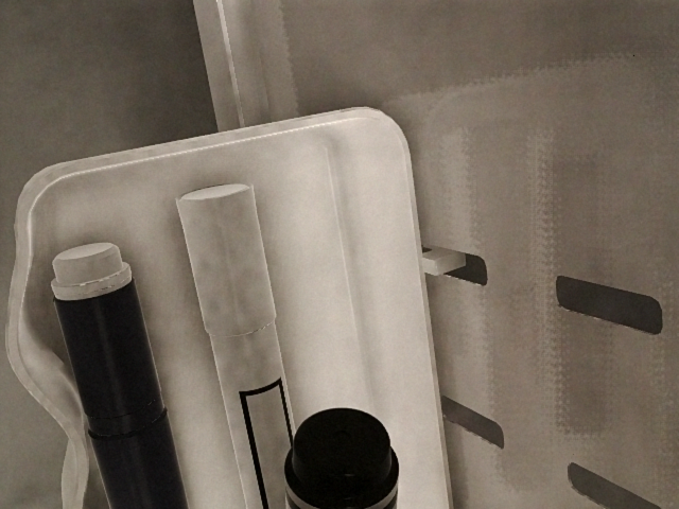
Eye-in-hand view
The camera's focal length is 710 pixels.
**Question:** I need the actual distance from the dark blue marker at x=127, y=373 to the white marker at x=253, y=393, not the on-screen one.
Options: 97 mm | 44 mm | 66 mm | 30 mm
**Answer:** 30 mm

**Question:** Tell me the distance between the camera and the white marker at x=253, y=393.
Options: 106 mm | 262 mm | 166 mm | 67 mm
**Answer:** 166 mm

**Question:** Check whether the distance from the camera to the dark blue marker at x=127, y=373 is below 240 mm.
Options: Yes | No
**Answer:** Yes

